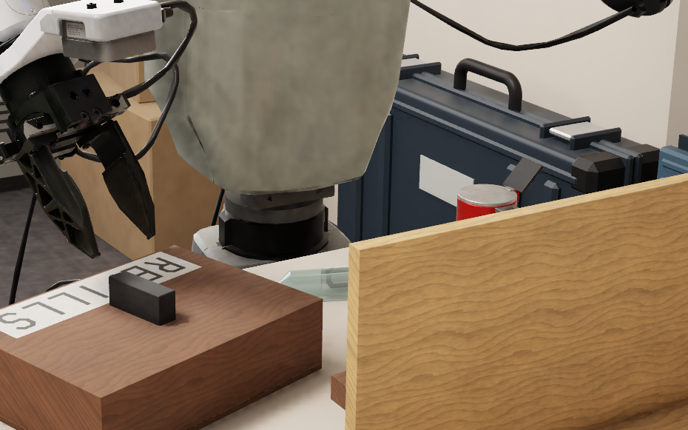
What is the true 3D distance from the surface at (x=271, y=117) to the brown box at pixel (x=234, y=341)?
31 centimetres
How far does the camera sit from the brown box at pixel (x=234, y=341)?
82 centimetres
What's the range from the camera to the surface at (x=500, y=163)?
222 centimetres
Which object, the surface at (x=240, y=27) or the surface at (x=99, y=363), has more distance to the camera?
the surface at (x=240, y=27)
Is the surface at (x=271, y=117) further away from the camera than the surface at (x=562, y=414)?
yes
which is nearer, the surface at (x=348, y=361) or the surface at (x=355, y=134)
the surface at (x=348, y=361)
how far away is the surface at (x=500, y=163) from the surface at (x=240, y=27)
122 centimetres
